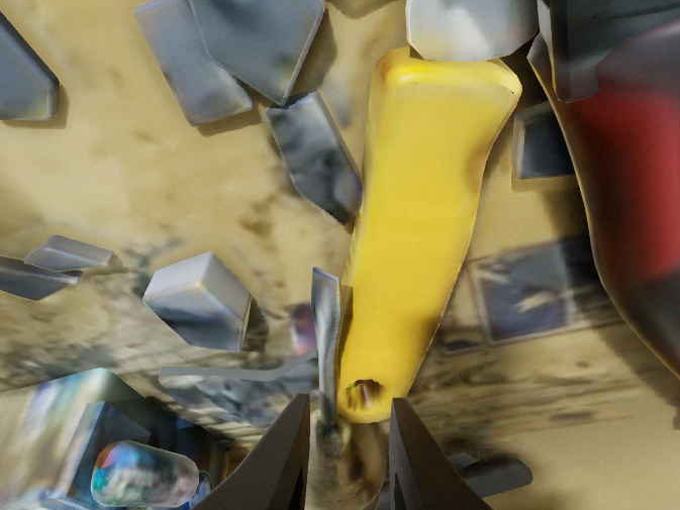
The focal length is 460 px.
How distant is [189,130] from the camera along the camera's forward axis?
0.080m

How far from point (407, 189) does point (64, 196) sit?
0.067 meters

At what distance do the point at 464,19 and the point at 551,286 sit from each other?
69 millimetres

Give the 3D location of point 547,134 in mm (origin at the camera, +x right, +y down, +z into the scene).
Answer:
(34, -20, 75)

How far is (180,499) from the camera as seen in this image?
0.132 m

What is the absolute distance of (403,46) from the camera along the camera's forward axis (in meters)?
0.070

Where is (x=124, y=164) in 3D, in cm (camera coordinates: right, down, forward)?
(-4.0, -1.7, 8.5)

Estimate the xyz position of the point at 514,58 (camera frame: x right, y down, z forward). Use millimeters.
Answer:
(27, -30, 70)

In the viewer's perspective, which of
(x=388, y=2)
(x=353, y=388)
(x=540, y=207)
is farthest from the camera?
(x=353, y=388)

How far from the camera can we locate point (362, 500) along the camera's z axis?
5.24 inches

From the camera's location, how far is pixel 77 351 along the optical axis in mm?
129

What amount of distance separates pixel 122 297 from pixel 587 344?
11.9 cm

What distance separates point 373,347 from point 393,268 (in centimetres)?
2.6

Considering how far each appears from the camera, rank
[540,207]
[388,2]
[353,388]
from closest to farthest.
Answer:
[388,2] < [540,207] < [353,388]

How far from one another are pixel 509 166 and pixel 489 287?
0.034 meters

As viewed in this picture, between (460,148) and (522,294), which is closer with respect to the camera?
(460,148)

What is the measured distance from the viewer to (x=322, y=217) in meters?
0.094

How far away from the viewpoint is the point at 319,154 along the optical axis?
0.079 meters

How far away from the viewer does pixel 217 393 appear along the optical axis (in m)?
0.138

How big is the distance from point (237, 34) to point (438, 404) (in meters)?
0.121

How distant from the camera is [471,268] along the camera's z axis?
0.342 feet

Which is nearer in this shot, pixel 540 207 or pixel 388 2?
pixel 388 2
